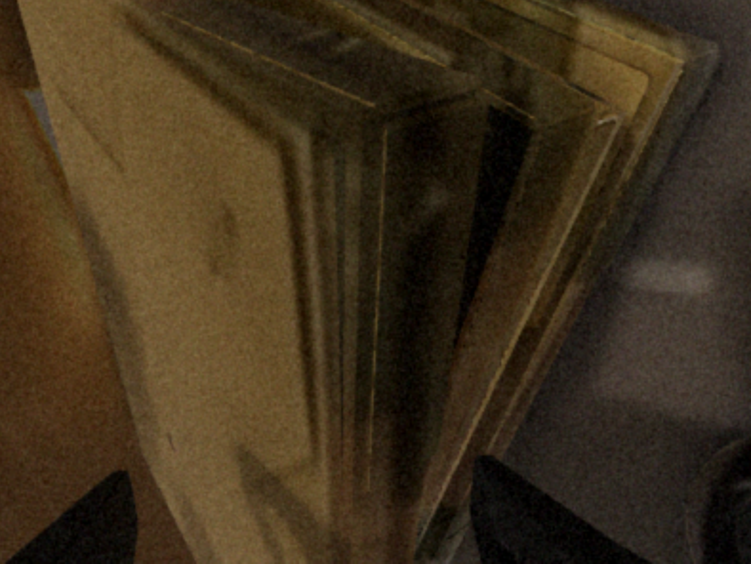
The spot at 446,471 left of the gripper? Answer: No.
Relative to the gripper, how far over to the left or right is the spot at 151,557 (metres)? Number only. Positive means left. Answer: +0.107
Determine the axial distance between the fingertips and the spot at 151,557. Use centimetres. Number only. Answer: 25.3
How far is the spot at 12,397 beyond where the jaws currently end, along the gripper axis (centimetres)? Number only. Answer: 22.6
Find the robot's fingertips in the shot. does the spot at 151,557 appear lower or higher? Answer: Lower.
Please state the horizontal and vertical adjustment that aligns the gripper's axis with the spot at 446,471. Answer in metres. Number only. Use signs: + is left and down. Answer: (-0.050, +0.059)
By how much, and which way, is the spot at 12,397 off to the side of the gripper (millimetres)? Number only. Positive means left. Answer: +171
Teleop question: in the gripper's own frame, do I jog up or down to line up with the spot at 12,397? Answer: down
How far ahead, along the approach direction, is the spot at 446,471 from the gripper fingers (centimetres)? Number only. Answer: 6.8
